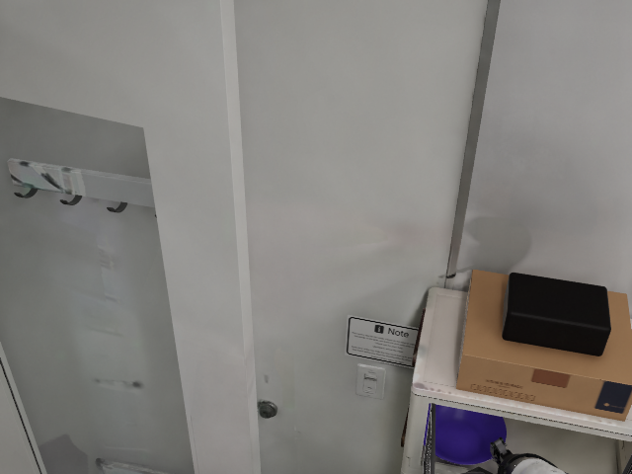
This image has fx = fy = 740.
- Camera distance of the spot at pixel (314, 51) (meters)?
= 1.40
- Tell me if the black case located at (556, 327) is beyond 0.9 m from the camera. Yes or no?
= Yes.
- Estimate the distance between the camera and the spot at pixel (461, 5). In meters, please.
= 1.28
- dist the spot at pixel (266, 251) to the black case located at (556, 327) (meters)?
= 0.69
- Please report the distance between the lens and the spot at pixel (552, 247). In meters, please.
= 1.52
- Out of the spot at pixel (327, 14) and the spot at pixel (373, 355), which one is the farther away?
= spot at pixel (373, 355)
